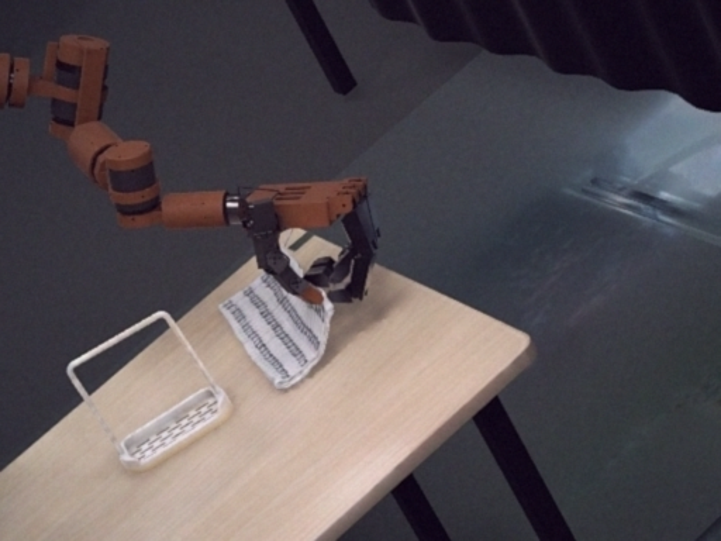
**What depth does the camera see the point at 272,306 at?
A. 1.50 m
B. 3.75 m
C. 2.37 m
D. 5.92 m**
B

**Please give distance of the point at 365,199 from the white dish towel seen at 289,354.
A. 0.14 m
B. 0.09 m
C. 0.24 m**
C

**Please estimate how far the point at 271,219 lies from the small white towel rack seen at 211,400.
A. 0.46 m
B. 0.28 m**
B

